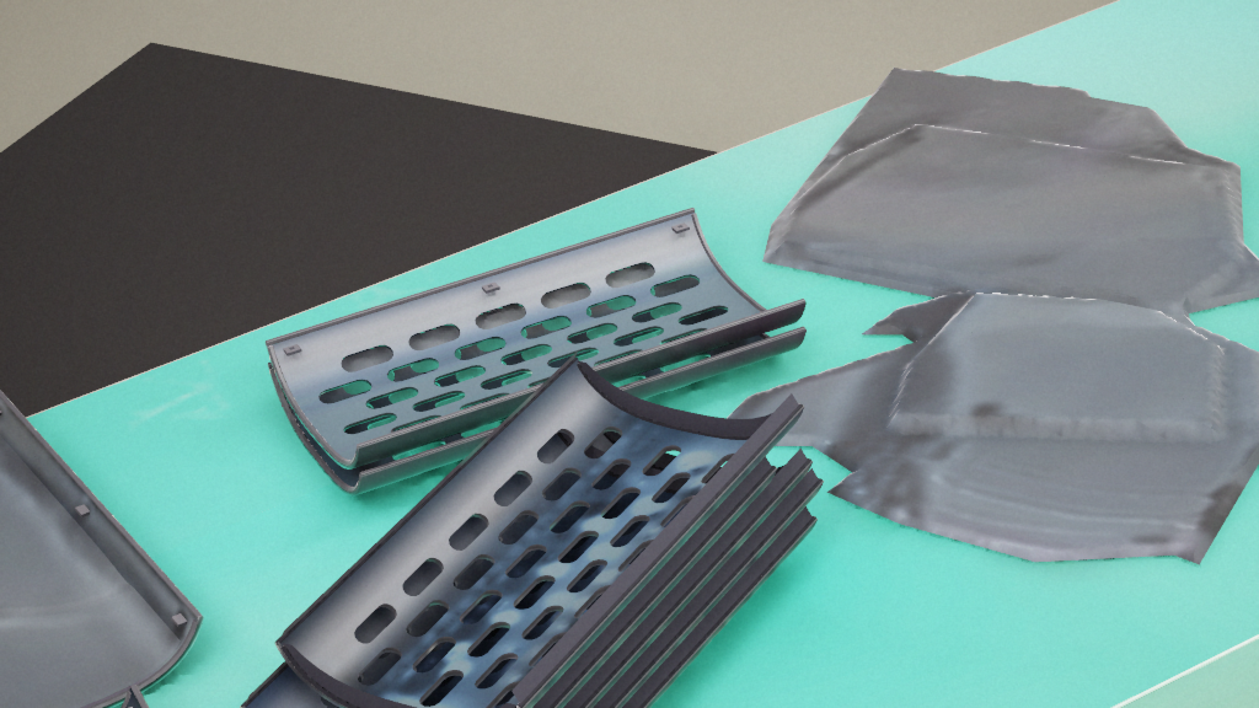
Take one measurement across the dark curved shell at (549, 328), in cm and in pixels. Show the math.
Real span ~ 18.1 cm
Opposite edges: (292, 409), (726, 274)
Span in pixels = sqrt((726 - 292)**2 + (409 - 274)**2) = 455 px
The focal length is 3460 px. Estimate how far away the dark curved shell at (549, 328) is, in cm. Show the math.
Distance from the camera = focal length * real span / span in pixels = 3460 * 18.1 / 455 = 137.6 cm
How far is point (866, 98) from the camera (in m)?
1.493
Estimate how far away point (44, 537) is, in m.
1.236
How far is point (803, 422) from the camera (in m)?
1.272
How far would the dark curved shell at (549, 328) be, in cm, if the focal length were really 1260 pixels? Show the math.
Distance from the camera = focal length * real span / span in pixels = 1260 * 18.1 / 455 = 50.1 cm
